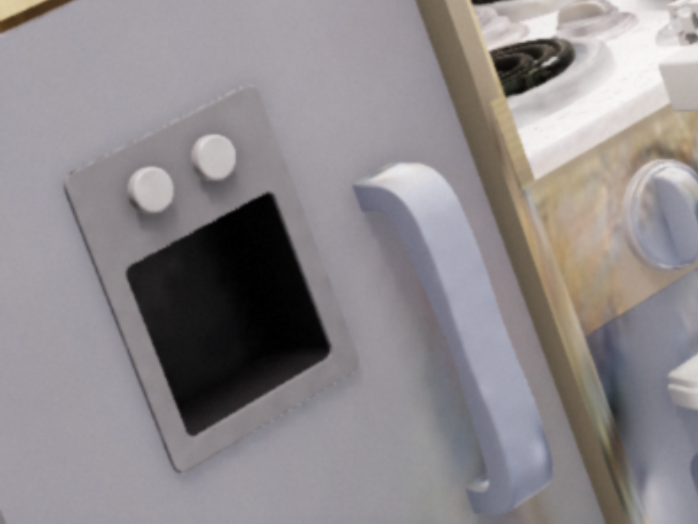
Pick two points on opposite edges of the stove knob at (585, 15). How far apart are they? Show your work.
True span: about 3.6 cm
Edges: (556, 25), (616, 5)
Span in pixels = sqrt((616 - 556)^2 + (25 - 5)^2) = 63 px
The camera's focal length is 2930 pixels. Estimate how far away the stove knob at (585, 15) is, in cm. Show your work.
Distance from the camera = focal length * true span / span in pixels = 2930 * 3.6 / 63 = 167.4 cm
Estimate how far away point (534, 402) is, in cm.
133.7
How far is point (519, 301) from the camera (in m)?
1.389
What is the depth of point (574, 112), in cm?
143.7
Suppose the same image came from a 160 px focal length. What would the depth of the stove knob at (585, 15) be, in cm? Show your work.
Distance from the camera = focal length * true span / span in pixels = 160 * 3.6 / 63 = 9.1 cm
